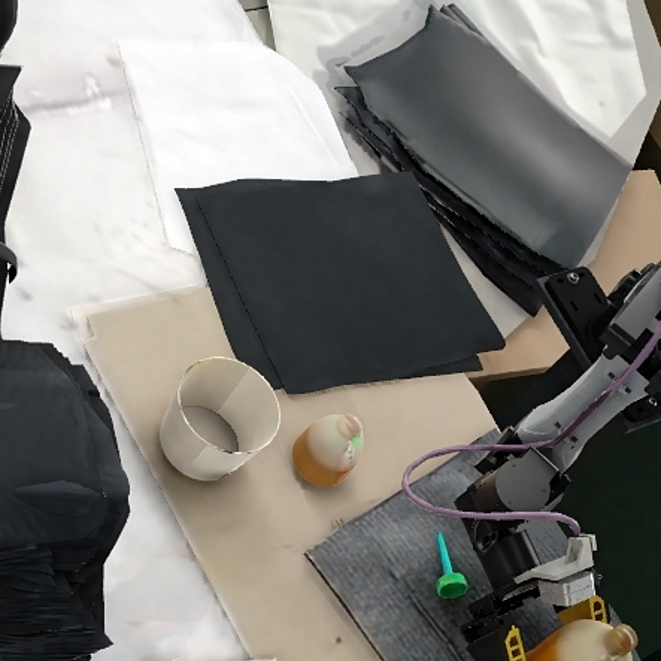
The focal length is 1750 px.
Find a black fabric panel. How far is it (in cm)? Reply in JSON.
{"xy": [330, 281], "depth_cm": 204.2}
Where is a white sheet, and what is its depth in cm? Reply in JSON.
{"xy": [202, 120], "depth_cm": 209.8}
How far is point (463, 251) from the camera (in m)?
2.35
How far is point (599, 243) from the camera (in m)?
2.48
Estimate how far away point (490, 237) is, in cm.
235.5
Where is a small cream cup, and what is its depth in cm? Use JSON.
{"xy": [196, 439], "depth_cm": 175.8}
